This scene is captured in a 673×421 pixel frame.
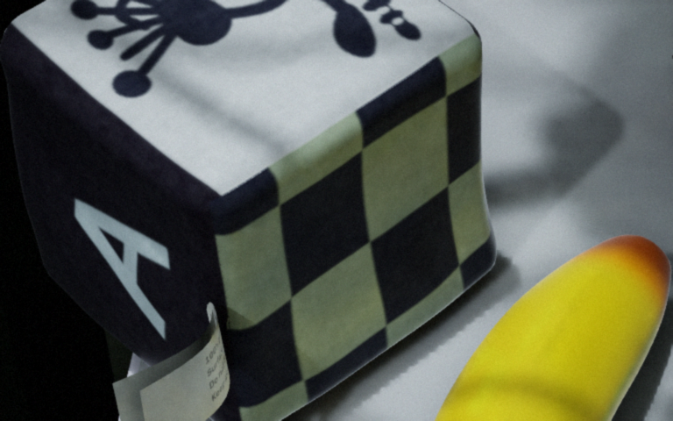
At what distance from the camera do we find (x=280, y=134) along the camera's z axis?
0.514m

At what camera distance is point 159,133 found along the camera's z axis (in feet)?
1.698

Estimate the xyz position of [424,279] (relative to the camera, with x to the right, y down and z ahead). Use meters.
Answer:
(0.020, 0.016, 0.563)

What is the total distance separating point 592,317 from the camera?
1.771ft

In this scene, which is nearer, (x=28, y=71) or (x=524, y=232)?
(x=28, y=71)

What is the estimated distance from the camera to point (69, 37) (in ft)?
1.766

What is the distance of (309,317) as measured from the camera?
0.542 meters

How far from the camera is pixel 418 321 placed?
0.569 metres

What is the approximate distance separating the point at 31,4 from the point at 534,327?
0.487 m

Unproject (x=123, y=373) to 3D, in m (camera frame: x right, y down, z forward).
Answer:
(-0.134, 0.103, 1.559)

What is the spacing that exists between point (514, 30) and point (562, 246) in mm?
80

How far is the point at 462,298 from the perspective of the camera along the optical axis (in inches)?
23.01

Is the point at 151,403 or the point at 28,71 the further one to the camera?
the point at 28,71

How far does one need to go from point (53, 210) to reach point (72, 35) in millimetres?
47

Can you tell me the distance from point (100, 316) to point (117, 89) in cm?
6.7

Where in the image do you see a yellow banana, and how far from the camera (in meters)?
[537, 350], 0.529 meters

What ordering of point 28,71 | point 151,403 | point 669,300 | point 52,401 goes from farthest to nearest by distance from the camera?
point 52,401 > point 669,300 > point 28,71 > point 151,403

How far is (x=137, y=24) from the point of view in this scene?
1.774ft
